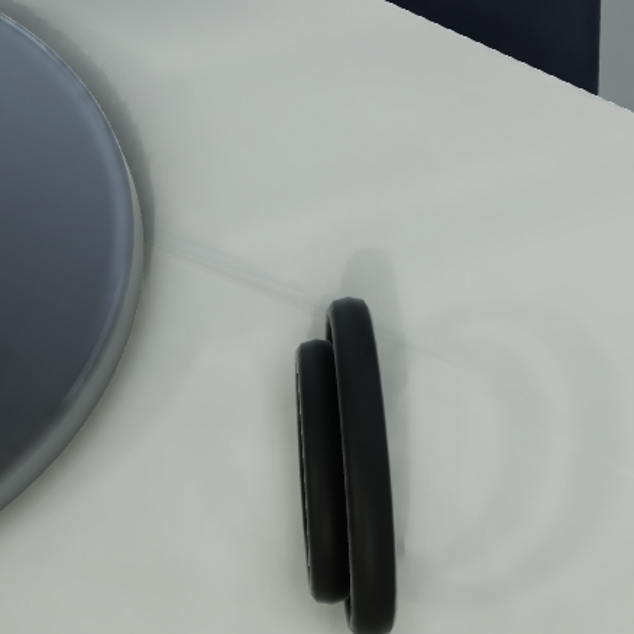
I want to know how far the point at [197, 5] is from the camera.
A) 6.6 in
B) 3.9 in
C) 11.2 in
C

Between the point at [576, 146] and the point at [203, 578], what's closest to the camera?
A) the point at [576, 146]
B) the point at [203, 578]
B

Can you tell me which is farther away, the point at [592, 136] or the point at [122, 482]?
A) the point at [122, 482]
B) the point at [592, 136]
B

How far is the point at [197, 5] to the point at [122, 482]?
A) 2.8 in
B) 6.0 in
B

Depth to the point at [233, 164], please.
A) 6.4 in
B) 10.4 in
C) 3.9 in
B

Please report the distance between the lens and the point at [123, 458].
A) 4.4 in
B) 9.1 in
B

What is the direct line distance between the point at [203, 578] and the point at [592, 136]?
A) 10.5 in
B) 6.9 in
B

